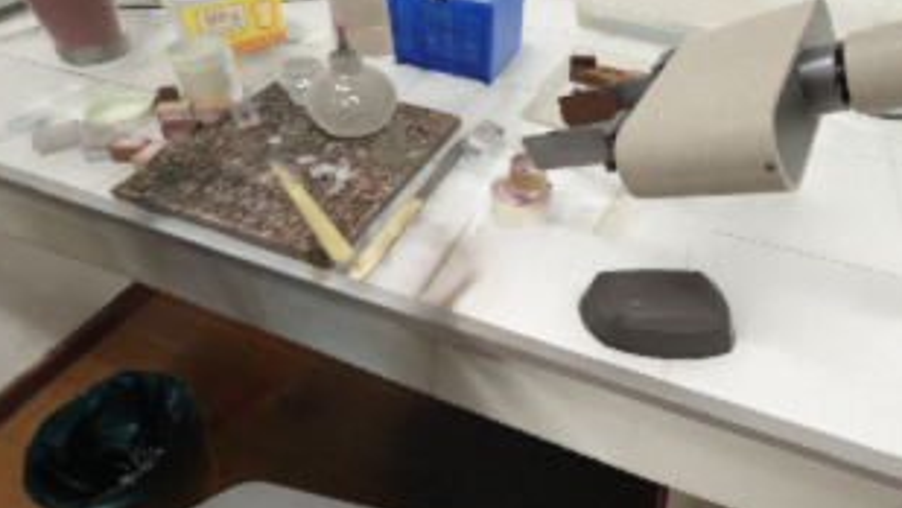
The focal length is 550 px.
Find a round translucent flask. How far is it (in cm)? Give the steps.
Location: (348, 97)
Edges: (318, 70), (382, 125)
Apparent span = sqrt((382 - 318)**2 + (125 - 70)**2) = 84 px
True span ~ 7.4 cm
Distance from the camera = focal length * true span / apparent span = 550 * 7.4 / 84 = 48.5 cm
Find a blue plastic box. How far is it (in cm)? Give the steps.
Location: (433, 36)
Edges: (388, 11), (522, 34)
Apparent span = sqrt((522 - 388)**2 + (34 - 11)**2) = 136 px
True span ~ 15.3 cm
Distance from the camera = focal length * true span / apparent span = 550 * 15.3 / 136 = 61.9 cm
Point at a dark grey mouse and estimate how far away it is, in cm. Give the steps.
Location: (634, 322)
Edges: (578, 313), (731, 313)
Apparent span = 731 - 578 = 153 px
True span ~ 9.4 cm
Distance from the camera = focal length * true span / apparent span = 550 * 9.4 / 153 = 33.8 cm
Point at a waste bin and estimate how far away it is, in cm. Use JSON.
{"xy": [91, 427], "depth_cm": 107.0}
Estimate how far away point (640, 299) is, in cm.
33.7
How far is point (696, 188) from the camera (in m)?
0.277
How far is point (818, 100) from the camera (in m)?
0.277
